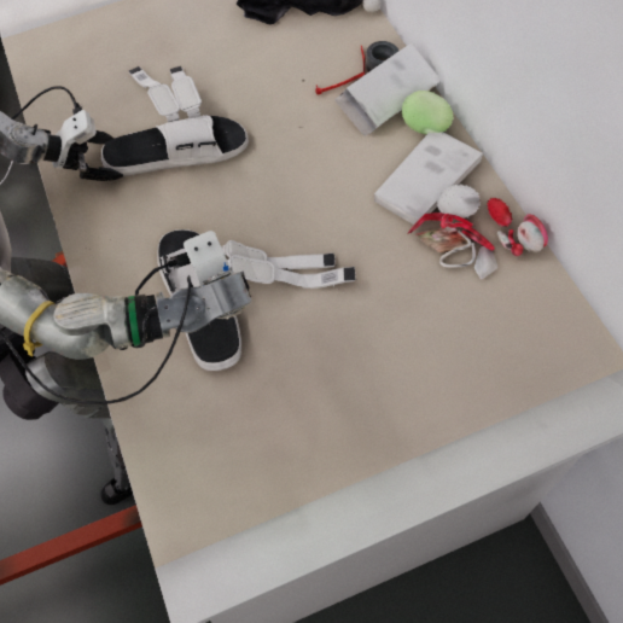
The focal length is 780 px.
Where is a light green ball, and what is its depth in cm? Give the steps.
Pixel: (432, 106)
Opposite edges: (402, 104), (451, 121)
Apparent span = √((451 − 402)² + (121 − 104)²) = 52 px
True span ≈ 9.9 cm
Depth = focal length × true span / apparent span = 780 × 9.9 / 52 = 148.5 cm
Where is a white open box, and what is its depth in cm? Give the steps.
Pixel: (374, 87)
Opposite edges: (349, 117), (426, 61)
Apparent span = √((426 − 349)² + (117 − 61)²) = 95 px
True span ≈ 19.1 cm
Depth = focal length × true span / apparent span = 780 × 19.1 / 95 = 156.8 cm
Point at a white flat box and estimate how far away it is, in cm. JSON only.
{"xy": [403, 186], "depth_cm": 137.2}
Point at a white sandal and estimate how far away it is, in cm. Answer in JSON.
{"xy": [143, 155], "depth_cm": 143.4}
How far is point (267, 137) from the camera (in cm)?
147.9
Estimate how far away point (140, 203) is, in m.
1.406
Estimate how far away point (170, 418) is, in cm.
118.3
